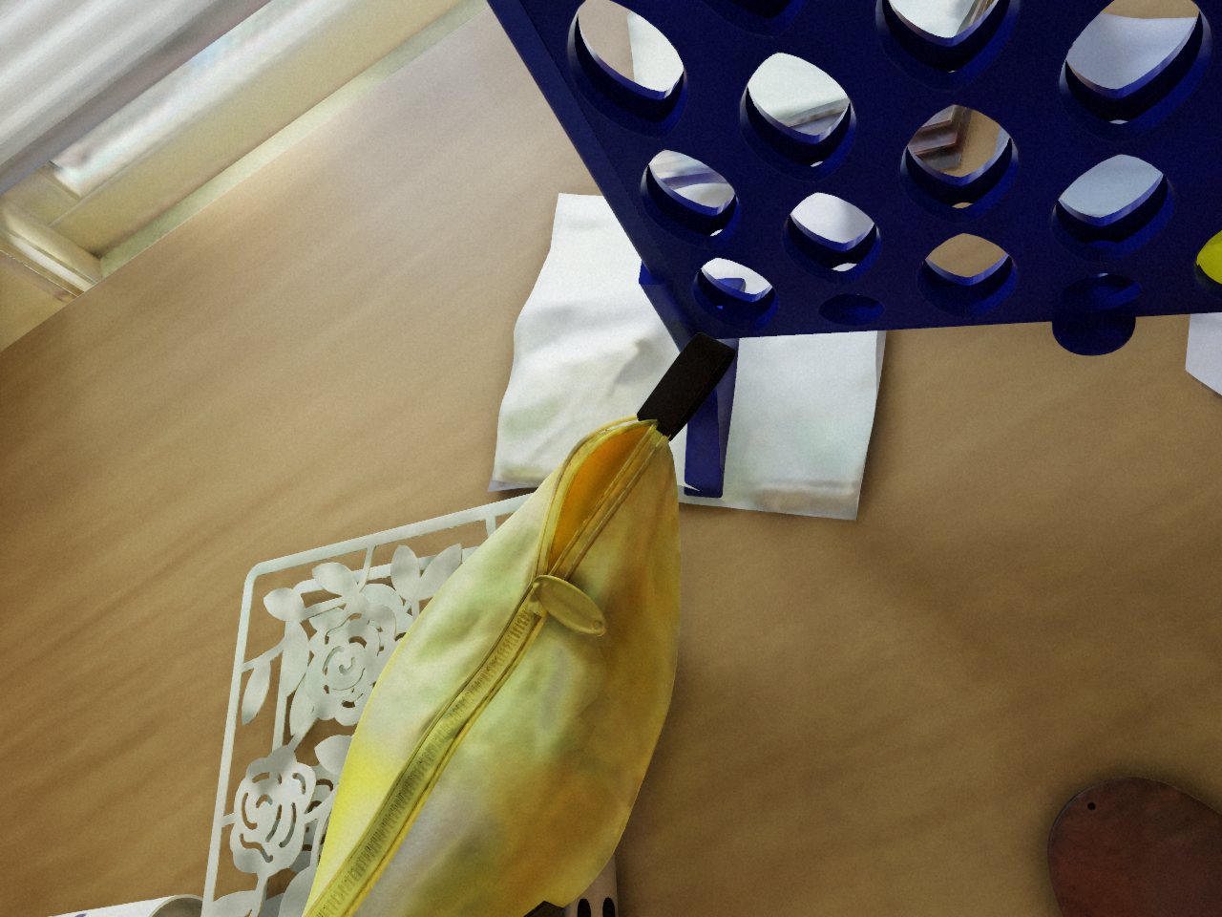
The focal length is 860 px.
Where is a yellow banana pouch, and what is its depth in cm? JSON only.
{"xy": [545, 730], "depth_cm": 26.1}
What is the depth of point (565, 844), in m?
0.255
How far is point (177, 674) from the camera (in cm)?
41.9
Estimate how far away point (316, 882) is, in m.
0.253
